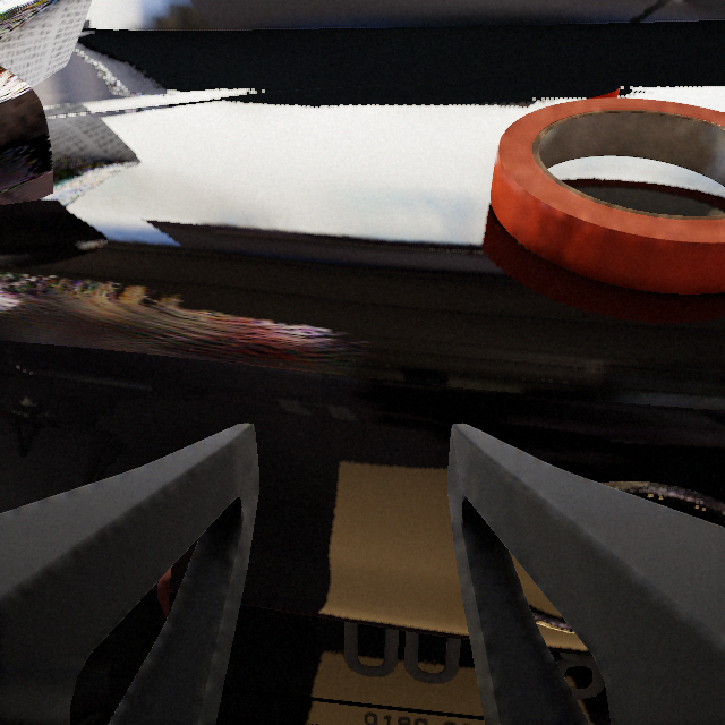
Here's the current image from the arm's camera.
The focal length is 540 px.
Q1. So which is further, the orange tape roll near [640, 263] or the surface at [193, 163]?
A1. Looks like the surface at [193, 163].

Q2. How far from the surface at [299, 454] is the orange tape roll near [640, 263]? No need to be exact.
A2. The distance is about 0.11 m.

Q3. Are the camera and the surface at [510, 245] separated by more than 0.07 m?
A3. Yes.

Q4. Camera-to-surface at [299, 454] range? No need to be exact.
A4. About 0.17 m from the camera.

Q5. Tell me if the surface at [87, 293] is beyond 0.2 m from the camera.
A5. No.

Q6. What distance separates the surface at [450, 364] from the camera? No need to be exact.
A6. The surface at [450, 364] sits about 0.15 m away.

Q7. Distance between the surface at [450, 364] and the surface at [521, 414] please
No need to be exact.
A7. It comes to 0.02 m.

